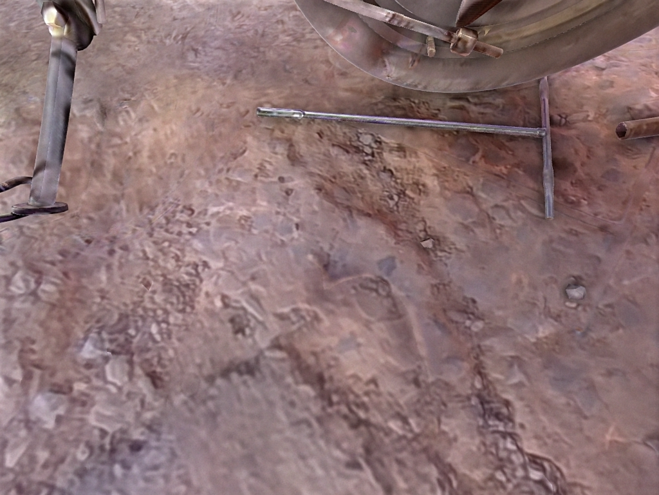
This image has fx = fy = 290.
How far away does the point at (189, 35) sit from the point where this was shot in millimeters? 405 mm
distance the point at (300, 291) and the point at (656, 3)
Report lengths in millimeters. 339 mm
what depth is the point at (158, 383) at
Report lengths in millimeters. 247 mm
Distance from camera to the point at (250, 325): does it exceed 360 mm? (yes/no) no
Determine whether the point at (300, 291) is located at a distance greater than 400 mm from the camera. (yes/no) no
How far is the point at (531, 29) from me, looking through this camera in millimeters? 243 mm
